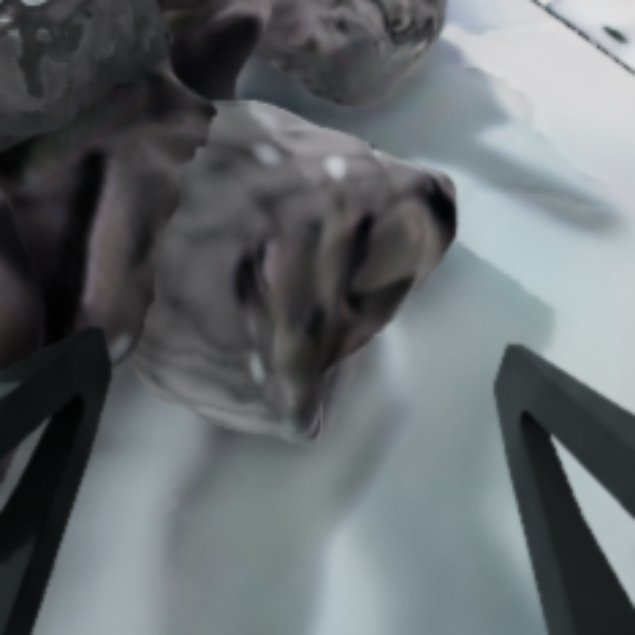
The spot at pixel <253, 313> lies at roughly 120mm from the camera.
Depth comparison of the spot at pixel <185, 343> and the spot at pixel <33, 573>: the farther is the spot at pixel <185, 343>.
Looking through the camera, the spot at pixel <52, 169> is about 113mm away.
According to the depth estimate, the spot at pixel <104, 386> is 116mm from the camera.
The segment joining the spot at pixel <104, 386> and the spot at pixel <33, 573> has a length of 37mm.
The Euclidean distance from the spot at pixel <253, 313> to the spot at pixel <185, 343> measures 20mm.
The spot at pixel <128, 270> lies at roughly 122mm from the camera.
